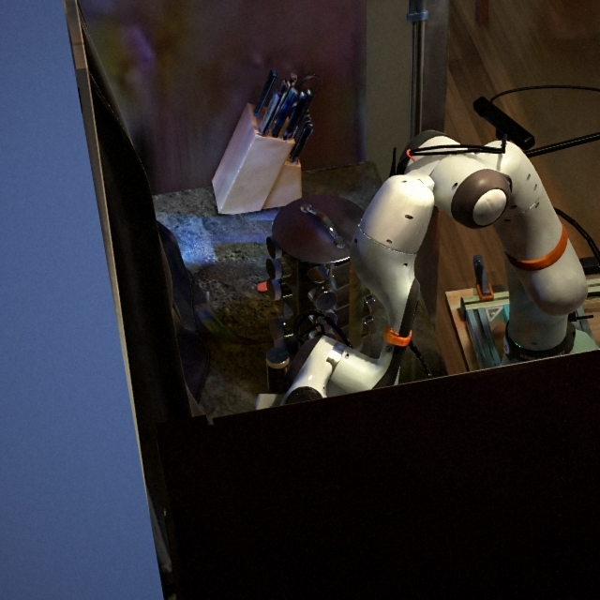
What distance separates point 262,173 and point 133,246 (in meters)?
1.008

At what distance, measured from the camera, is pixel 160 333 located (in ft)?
9.573

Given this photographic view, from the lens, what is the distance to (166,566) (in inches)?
121.64

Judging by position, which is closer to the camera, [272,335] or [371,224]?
[371,224]

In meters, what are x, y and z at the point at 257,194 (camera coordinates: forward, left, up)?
(3.794, 0.091, 0.226)

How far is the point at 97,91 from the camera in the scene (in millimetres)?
2590

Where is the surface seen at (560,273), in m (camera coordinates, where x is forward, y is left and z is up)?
(3.135, -0.461, 0.047)

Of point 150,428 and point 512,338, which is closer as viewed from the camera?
point 150,428

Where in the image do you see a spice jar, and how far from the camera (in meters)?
(323, 303), 3.310 meters

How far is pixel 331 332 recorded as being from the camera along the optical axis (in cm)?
338.5

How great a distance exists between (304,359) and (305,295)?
31.3cm

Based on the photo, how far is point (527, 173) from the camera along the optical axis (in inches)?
119.27

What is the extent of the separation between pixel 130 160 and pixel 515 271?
89.2 cm

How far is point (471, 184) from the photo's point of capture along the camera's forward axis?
291.2cm

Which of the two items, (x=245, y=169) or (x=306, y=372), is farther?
(x=245, y=169)

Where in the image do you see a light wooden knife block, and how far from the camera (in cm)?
(247, 186), 377.2 cm

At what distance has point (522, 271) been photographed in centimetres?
315.9

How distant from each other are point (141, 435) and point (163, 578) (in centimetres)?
31.0

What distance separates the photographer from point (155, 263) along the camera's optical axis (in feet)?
9.263
